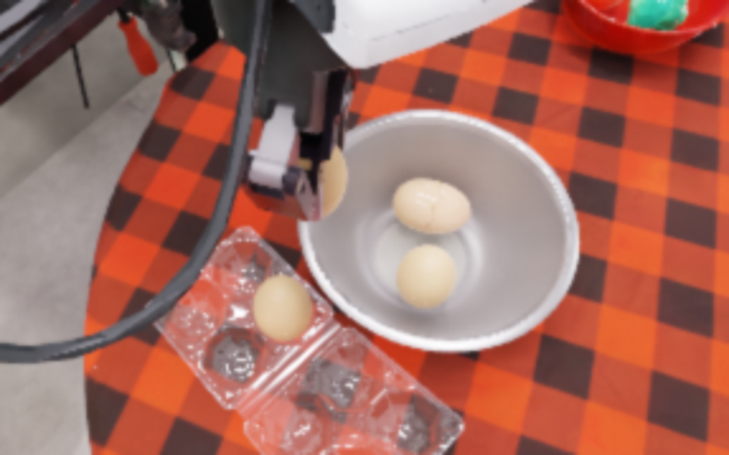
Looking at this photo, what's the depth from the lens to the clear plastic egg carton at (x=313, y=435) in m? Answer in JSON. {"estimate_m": 0.380}
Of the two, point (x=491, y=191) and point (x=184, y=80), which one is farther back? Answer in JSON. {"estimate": "point (x=184, y=80)"}
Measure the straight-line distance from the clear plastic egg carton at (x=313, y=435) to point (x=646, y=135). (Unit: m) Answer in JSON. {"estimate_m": 0.409}
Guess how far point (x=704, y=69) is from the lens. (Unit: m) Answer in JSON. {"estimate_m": 0.583}
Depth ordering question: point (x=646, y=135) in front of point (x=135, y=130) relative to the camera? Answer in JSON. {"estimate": true}
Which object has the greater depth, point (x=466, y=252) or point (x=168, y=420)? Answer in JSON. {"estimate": "point (x=466, y=252)"}
